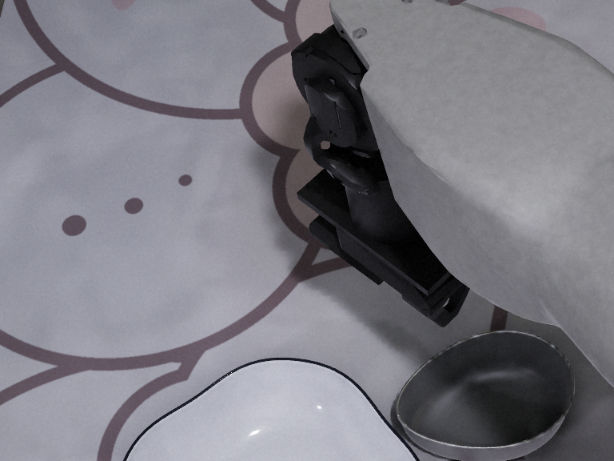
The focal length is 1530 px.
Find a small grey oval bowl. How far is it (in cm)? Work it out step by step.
Position in the image: (517, 412)
Edge pixels: (398, 395), (573, 395)
Apparent span = 573 - 398 = 175 px
True span ≈ 11.4 cm
Depth = focal length · true span / apparent span = 1530 · 11.4 / 175 = 99.7 cm
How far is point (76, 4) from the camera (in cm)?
125.3
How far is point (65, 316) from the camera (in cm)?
109.7
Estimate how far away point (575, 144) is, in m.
0.637
